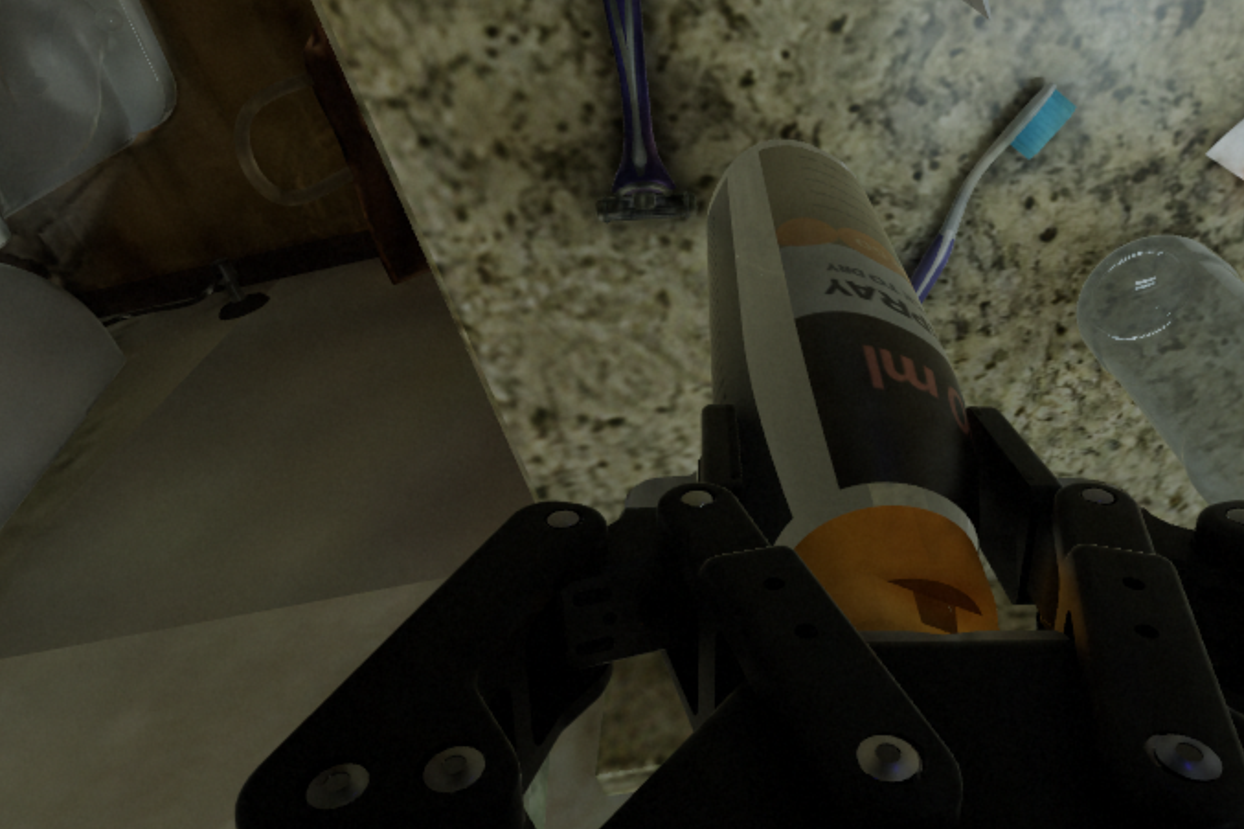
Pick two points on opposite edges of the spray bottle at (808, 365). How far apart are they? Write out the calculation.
Real size ≈ 4.9 cm
Edge pixels: (711, 393), (933, 330)
Apparent size = sqrt((933 - 711)^2 + (393 - 330)^2) = 231 px
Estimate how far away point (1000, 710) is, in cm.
8.8
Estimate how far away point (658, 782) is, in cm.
7.9
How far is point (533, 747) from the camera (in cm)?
10.7
